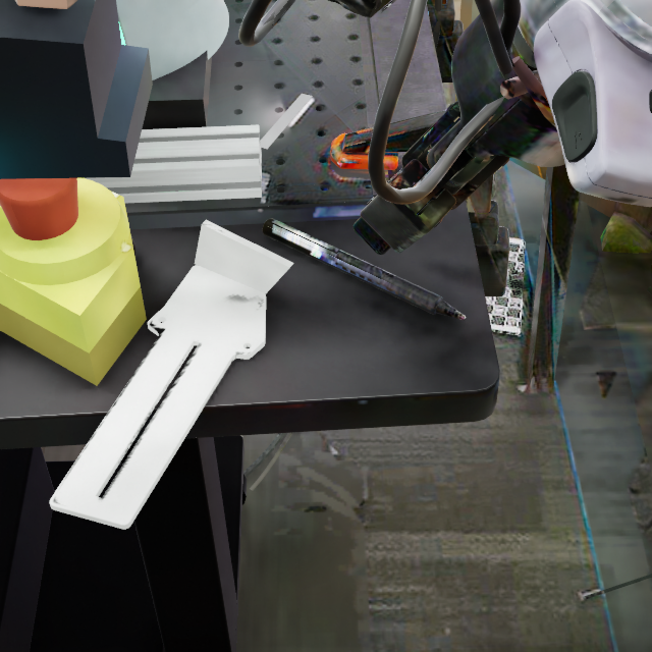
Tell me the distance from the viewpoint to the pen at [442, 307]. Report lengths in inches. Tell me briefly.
26.2 in.
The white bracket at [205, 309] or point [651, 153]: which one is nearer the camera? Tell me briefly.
I'd say point [651, 153].
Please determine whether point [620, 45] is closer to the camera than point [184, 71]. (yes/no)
yes
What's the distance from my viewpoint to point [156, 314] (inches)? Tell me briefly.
The depth is 26.4 in.
